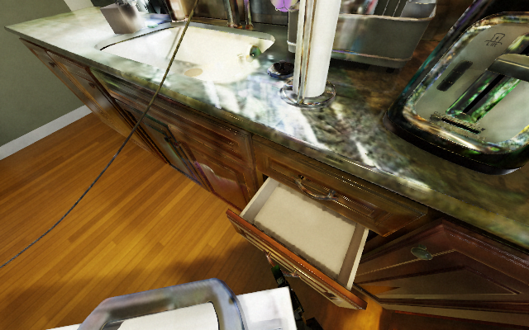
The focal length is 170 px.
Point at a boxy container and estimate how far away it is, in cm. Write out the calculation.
Pixel: (128, 11)
Edges: (109, 24), (137, 9)
Size in pixels = sqrt((137 - 109)^2 + (24 - 9)^2) = 32 px
Actual size ≈ 15.2 cm
Distance from the camera = focal length * actual size / size in pixels = 170 * 15.2 / 32 = 80.8 cm
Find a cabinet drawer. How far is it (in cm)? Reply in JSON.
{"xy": [371, 209], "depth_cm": 34.9}
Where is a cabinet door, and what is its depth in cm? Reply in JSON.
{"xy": [462, 278], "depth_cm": 33.4}
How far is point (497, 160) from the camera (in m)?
0.230
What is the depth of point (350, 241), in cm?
51.6
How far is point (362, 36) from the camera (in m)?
0.409
